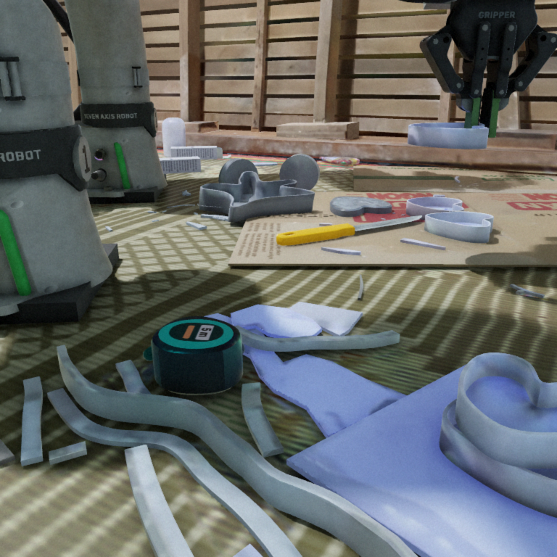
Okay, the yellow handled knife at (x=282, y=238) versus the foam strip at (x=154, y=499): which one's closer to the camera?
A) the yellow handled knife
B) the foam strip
B)
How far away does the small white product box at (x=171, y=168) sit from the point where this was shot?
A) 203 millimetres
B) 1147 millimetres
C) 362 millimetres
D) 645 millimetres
B)
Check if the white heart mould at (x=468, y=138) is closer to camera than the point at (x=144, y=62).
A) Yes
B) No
A)
